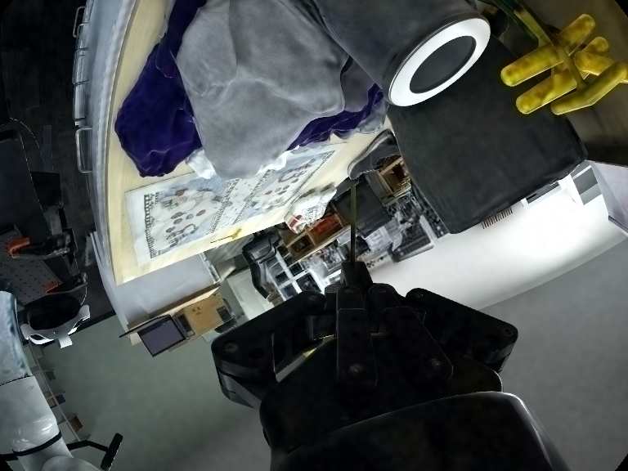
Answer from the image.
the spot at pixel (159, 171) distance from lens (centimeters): 29
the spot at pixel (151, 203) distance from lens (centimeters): 37
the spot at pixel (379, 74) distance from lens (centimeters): 14
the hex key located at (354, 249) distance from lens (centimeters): 16
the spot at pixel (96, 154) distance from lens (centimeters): 27
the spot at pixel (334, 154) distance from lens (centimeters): 66
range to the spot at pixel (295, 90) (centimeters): 17
